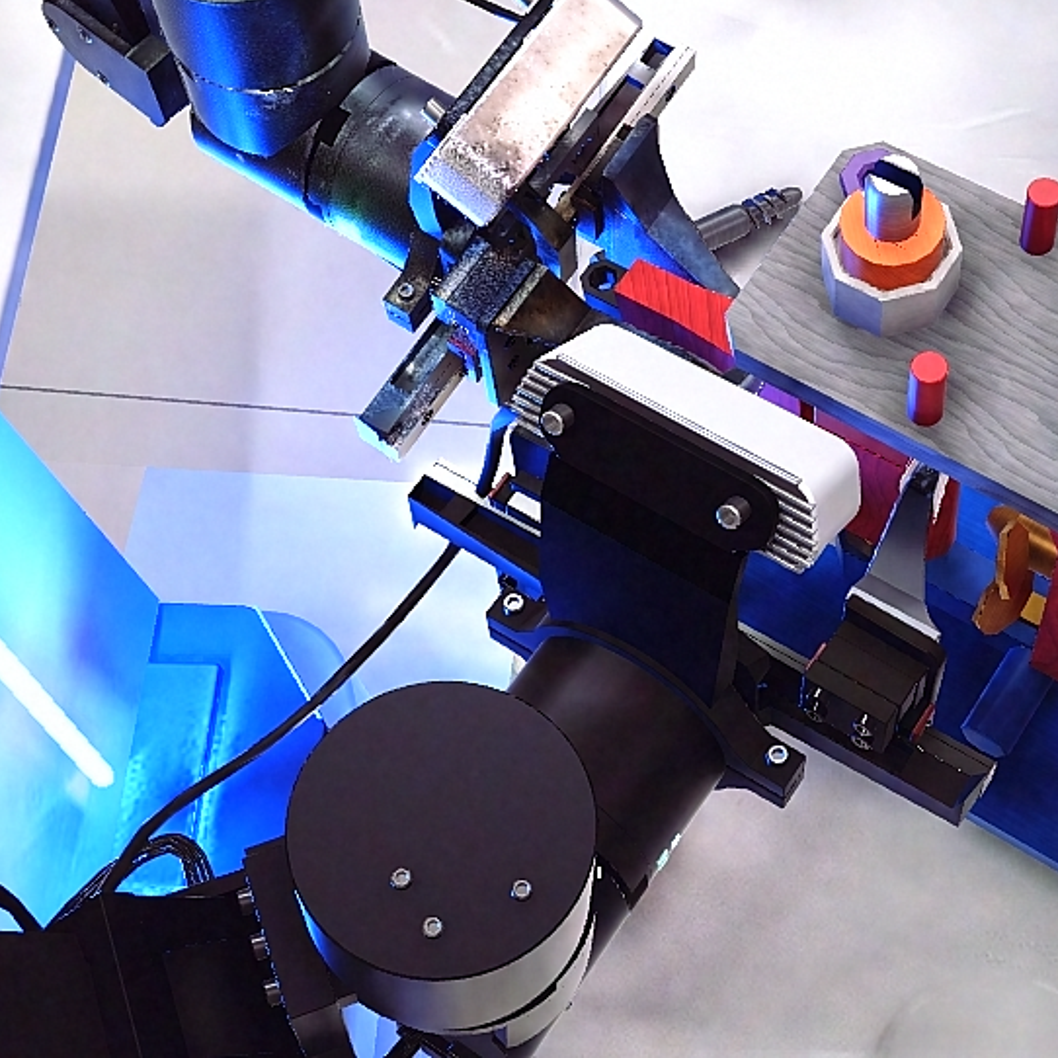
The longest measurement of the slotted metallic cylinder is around 2.2cm.
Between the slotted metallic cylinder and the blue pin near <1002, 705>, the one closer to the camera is the slotted metallic cylinder.
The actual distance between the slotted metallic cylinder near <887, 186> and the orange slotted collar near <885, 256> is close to 2.0cm.
